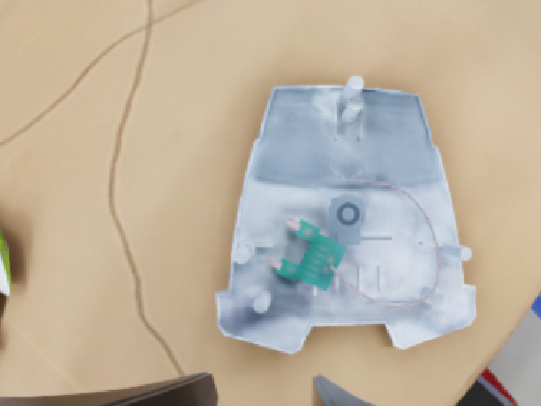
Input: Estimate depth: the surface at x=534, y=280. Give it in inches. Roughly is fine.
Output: 5 inches
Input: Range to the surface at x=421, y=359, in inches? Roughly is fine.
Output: 5 inches
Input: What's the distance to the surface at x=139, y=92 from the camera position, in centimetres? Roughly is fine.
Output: 15 centimetres
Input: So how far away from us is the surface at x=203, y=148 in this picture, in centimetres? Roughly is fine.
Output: 15 centimetres
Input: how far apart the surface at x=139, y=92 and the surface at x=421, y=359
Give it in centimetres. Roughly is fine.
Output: 19 centimetres
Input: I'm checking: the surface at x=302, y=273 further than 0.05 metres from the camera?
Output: yes
